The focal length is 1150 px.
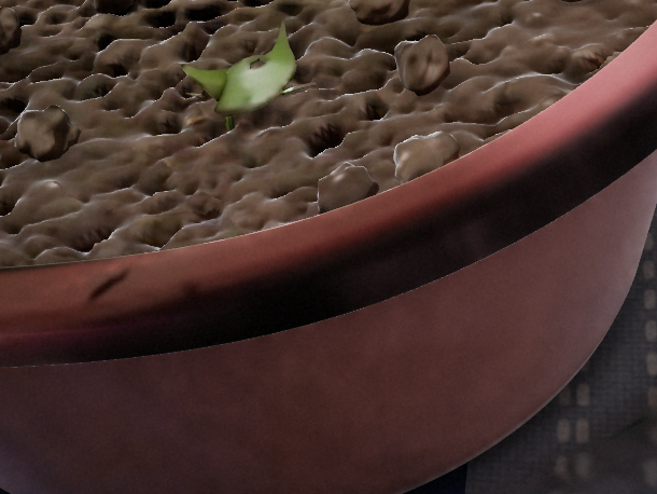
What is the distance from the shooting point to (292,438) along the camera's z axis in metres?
0.255

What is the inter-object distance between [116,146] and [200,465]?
8.8 cm

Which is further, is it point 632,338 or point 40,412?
point 632,338

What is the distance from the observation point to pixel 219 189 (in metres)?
0.277

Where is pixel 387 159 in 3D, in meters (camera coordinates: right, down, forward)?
(0.014, -0.021, 0.269)

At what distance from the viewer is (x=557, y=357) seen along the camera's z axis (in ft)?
0.943

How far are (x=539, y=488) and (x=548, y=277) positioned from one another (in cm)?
7.0

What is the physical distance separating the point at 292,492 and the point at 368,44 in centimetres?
12.4

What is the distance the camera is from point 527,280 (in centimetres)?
24.3

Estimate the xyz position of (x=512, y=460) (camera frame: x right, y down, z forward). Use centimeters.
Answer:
(4.8, 5.6, 30.0)

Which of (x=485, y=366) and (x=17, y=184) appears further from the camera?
(x=17, y=184)

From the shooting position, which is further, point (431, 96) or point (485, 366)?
point (431, 96)

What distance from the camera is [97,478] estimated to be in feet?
0.890

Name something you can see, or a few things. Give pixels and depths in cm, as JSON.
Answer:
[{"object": "soil clod", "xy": [36, 135], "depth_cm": 29.0}, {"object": "small green seedling", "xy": [242, 94], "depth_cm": 29.1}]

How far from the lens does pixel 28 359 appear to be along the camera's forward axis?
0.634 feet

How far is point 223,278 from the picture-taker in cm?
18.5

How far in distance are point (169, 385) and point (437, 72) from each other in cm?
10.7

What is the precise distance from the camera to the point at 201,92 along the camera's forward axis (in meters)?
0.313
